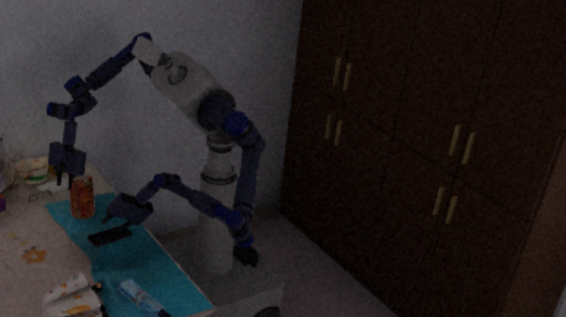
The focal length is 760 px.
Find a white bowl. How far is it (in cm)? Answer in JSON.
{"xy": [31, 167], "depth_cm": 342.0}
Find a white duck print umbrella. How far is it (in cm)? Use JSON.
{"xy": [72, 316], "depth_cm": 256.9}
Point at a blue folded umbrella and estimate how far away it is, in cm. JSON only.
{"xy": [130, 292], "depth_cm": 268.8}
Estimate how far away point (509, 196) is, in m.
3.00
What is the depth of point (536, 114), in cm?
279.0
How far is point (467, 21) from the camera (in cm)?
295.3
